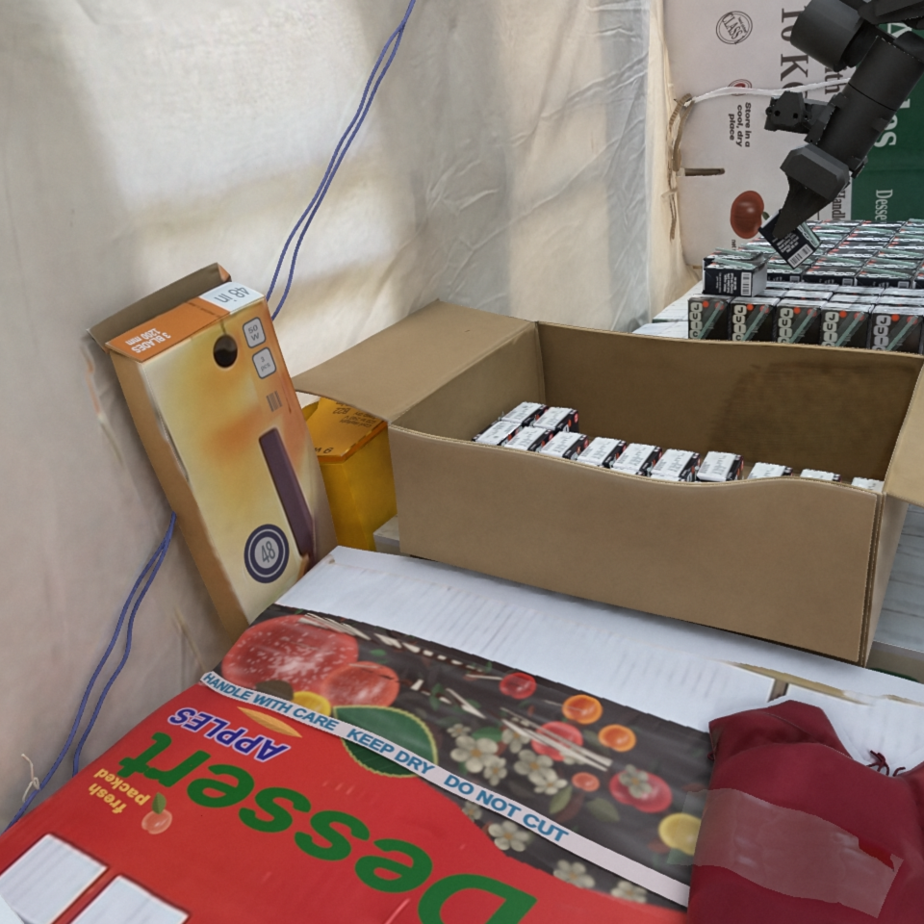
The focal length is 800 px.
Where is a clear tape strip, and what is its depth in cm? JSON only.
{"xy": [733, 837], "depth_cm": 42.0}
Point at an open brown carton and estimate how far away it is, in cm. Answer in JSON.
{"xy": [813, 553], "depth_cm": 51.9}
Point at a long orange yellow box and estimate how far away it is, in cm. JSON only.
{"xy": [236, 474], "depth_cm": 65.1}
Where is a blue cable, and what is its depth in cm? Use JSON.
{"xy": [144, 589], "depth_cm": 61.9}
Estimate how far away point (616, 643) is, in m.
0.58
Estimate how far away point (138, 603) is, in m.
0.62
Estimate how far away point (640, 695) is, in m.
0.54
